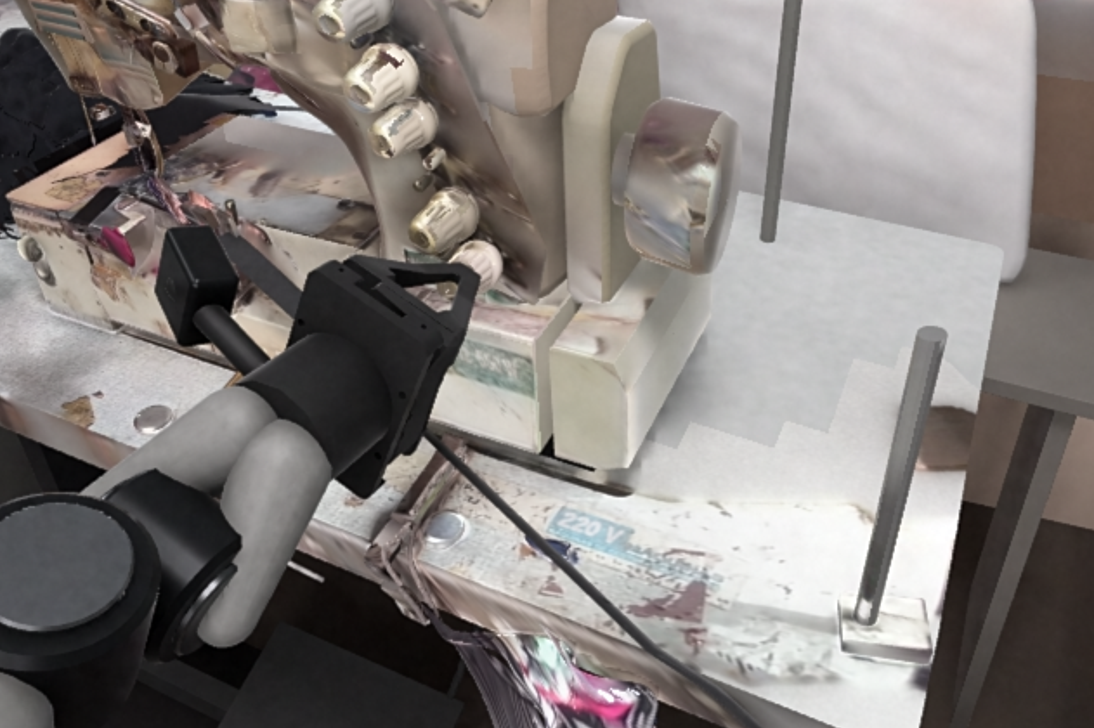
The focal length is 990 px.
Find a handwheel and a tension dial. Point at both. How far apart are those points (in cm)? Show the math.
Handwheel: pixel (654, 175), depth ≈ 51.7 cm
Tension dial: pixel (389, 84), depth ≈ 48.9 cm
Gap in the image plane ≈ 14.0 cm
Depth gap = 51.7 - 48.9 = 2.8 cm
Distance = sqrt(gap in the image plane^2 + depth gap^2) = sqrt(14.0^2 + 2.8^2) = 14.3 cm
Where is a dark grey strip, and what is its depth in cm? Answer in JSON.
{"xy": [529, 529], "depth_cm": 52.1}
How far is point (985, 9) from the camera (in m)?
0.958
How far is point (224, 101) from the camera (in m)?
0.909
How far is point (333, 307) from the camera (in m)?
0.427
